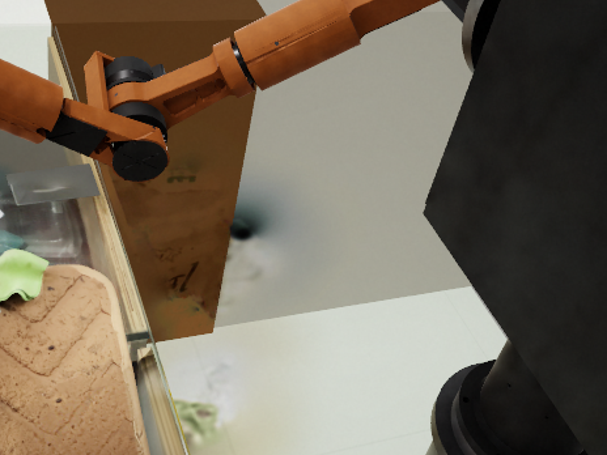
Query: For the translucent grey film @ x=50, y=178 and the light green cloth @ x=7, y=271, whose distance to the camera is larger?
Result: translucent grey film
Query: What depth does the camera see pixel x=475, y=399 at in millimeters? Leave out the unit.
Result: 765
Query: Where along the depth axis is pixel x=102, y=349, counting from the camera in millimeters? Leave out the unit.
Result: 1007
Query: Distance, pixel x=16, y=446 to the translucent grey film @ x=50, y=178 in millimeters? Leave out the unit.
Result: 448
